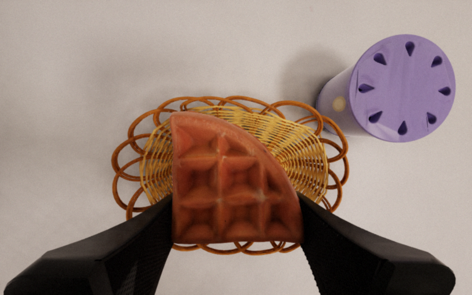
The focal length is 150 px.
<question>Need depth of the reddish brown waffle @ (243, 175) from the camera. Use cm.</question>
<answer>around 9.5 cm</answer>
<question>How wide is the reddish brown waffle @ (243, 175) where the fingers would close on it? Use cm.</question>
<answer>around 6.6 cm</answer>
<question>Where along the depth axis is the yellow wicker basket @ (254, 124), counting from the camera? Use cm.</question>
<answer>around 13.7 cm</answer>
